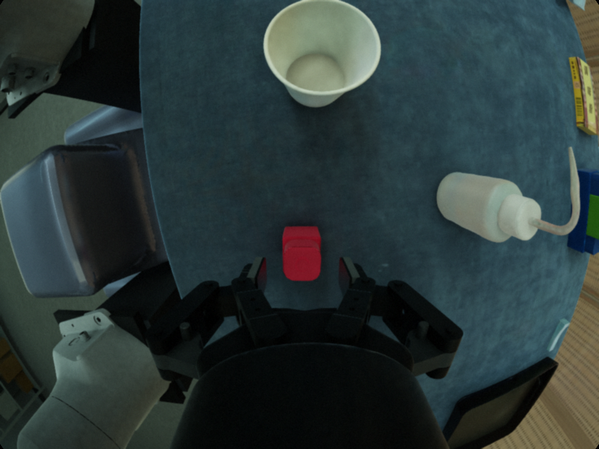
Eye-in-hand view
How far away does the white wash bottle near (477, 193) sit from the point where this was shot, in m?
About 0.172 meters
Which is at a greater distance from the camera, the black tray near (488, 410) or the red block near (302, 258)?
The black tray
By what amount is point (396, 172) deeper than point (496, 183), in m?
About 0.075 meters
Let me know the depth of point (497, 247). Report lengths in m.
About 0.254 meters
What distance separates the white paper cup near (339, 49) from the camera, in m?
About 0.179 meters
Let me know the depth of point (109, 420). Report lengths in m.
About 0.162 meters
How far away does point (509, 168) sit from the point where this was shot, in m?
About 0.230 meters
